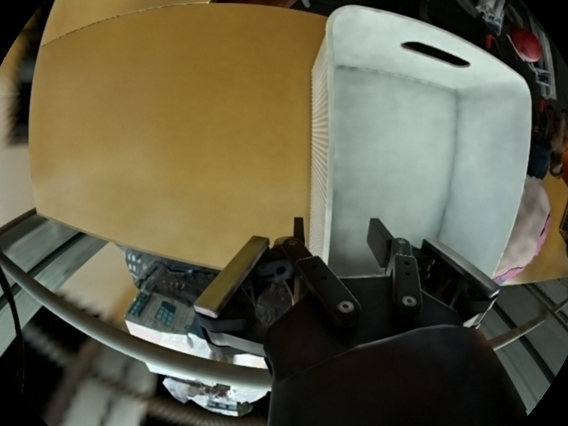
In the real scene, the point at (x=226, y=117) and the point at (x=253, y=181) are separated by 10.6 cm, point to point.
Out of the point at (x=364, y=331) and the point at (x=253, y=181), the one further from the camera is the point at (x=253, y=181).
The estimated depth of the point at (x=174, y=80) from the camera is 26.3 cm.
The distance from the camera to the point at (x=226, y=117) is 29.0 cm.
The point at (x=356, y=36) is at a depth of 16.2 cm.
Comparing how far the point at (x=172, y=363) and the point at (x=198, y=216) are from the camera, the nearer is the point at (x=172, y=363).
